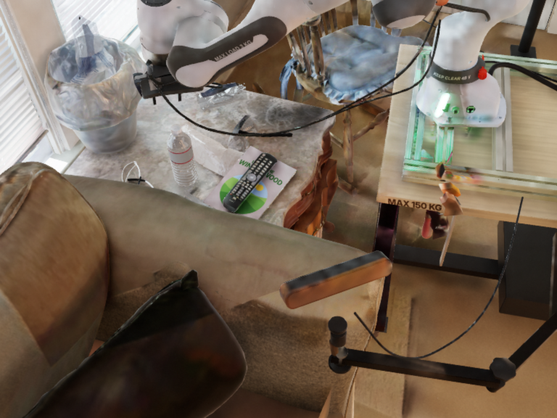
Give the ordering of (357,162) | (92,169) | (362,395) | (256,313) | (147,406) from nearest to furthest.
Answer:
(147,406), (256,313), (92,169), (362,395), (357,162)

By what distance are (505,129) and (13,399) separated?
1.26 meters

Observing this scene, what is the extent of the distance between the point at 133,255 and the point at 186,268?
133 millimetres

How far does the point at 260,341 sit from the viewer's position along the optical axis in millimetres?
1322

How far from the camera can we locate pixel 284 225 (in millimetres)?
1691

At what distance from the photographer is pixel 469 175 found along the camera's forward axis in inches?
55.54

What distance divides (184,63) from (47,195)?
1.338ft

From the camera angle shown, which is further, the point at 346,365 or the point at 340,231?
the point at 340,231

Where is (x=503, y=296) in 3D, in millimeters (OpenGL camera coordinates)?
(681, -264, -1849)

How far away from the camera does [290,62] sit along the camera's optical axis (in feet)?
7.48

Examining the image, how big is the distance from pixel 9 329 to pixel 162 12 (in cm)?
67.0

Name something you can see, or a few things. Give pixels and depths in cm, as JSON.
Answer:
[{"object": "wooden chair", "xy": [312, 22], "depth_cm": 192.2}, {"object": "clear water bottle", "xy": [180, 160], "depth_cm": 159.4}, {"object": "black remote control", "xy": [261, 166], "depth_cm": 165.7}]

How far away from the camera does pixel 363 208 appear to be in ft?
7.64

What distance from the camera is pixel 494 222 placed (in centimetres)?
226.7

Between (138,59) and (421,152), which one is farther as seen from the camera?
(138,59)

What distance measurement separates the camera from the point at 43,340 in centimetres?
122.8

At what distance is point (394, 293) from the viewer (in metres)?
2.08

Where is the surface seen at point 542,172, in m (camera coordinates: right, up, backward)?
(0.634, 0.088, -1.467)
